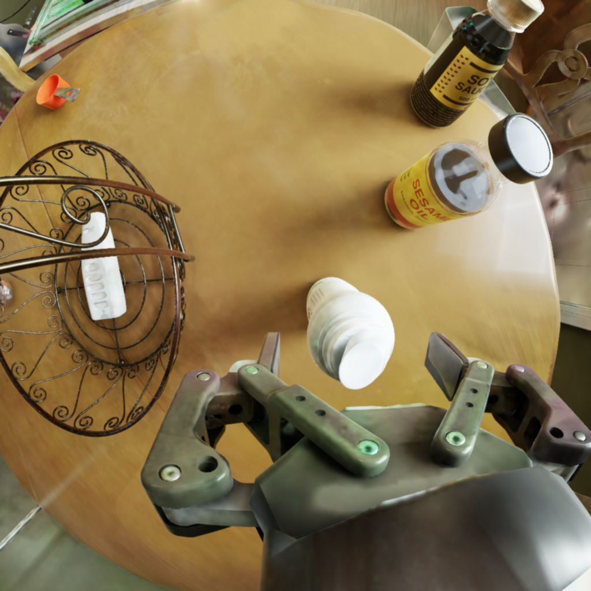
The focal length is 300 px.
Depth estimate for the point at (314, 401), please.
~8.6 centimetres

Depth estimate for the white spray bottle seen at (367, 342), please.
~12.5 centimetres

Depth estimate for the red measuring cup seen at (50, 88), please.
~28.8 centimetres

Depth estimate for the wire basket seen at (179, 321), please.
~21.8 centimetres

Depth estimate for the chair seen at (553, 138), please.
~53.1 centimetres

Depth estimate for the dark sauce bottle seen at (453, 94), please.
~22.0 centimetres

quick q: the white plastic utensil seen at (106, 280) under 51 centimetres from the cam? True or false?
true

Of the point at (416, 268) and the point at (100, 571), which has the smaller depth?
the point at (416, 268)

